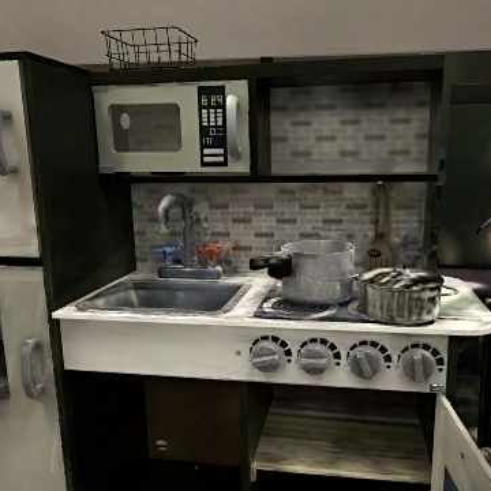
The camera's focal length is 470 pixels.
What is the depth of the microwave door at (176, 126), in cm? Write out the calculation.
True size ≈ 27.3 cm
Endpoints: (97, 129), (249, 125)
Apparent size = √((249 - 97)² + (129 - 125)²) = 152 px
Depth = focal length · true size / apparent size = 470 · 27.3 / 152 = 84.4 cm
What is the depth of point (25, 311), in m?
0.729
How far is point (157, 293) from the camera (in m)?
0.875
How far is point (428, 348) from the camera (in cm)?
64.6
